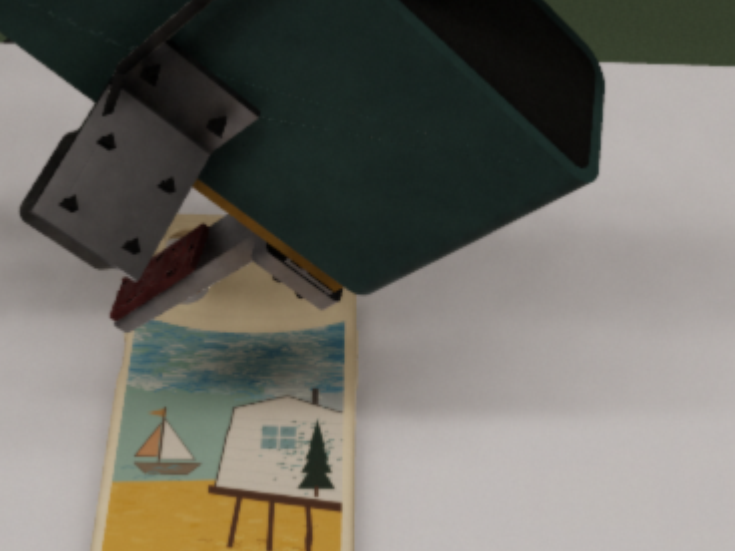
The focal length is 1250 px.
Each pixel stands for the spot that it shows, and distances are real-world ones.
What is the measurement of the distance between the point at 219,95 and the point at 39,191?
44 millimetres

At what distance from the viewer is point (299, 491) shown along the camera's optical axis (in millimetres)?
400

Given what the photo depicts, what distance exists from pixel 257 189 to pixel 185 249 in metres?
0.063

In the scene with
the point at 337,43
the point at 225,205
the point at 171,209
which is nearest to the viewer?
the point at 337,43

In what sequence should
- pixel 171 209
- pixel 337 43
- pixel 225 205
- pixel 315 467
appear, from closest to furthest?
pixel 337 43 < pixel 171 209 < pixel 225 205 < pixel 315 467

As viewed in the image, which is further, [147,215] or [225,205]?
[225,205]

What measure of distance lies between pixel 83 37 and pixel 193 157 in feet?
0.112

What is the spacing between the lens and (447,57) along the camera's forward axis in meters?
0.258

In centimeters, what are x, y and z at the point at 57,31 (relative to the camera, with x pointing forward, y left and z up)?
(27.2, 6.5, 5.1)

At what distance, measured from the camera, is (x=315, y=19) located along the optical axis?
0.256m

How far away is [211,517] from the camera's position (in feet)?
1.288

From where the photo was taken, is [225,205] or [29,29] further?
[225,205]

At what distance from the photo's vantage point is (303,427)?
1.368ft

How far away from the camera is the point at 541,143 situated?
0.271m

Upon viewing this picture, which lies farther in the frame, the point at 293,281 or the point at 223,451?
the point at 223,451

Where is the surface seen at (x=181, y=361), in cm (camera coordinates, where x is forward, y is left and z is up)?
(43.3, 6.4, -3.0)

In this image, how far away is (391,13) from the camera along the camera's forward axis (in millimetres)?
251

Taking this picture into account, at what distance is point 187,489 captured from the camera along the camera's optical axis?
0.399m

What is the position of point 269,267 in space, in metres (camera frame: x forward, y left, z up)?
(0.323, 0.025, 0.002)

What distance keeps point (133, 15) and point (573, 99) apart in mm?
100

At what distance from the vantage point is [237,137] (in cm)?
28.6

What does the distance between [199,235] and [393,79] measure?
107 millimetres
